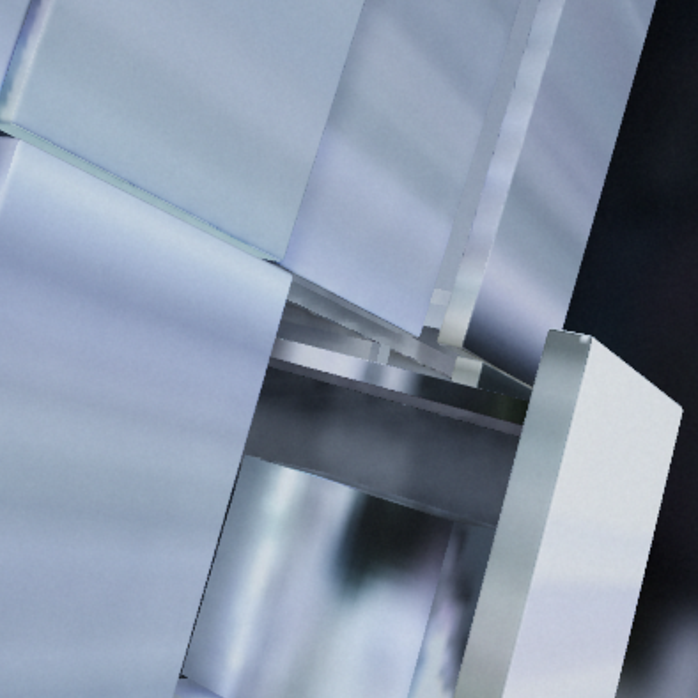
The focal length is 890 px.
Operator: whether the surface at <670, 287> is farther from the viewer than the surface at <252, 268>
Robot: Yes
Operator: Which of the surface at <131, 440> and the surface at <381, 110> is at the front, depth-wise?
Robot: The surface at <131, 440>
Operator: depth of the surface at <98, 599>
Robot: 12.6 in
Operator: What depth would a depth sensor at the camera report for the surface at <271, 268>?
Robot: 14.5 in
